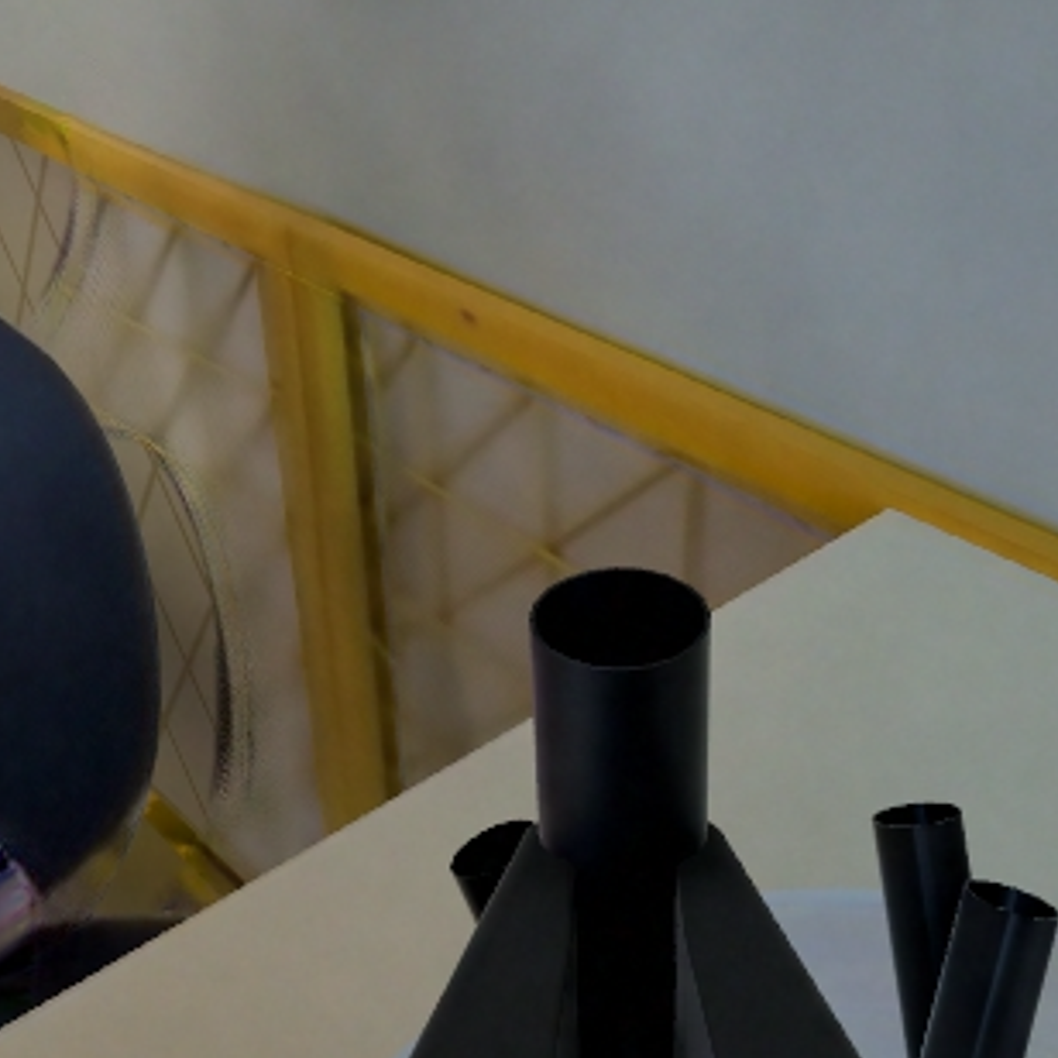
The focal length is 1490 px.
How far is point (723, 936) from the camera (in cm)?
8.6
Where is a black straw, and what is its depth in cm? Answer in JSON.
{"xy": [973, 1056], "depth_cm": 17.1}
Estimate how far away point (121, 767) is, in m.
0.780
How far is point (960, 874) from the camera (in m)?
0.185
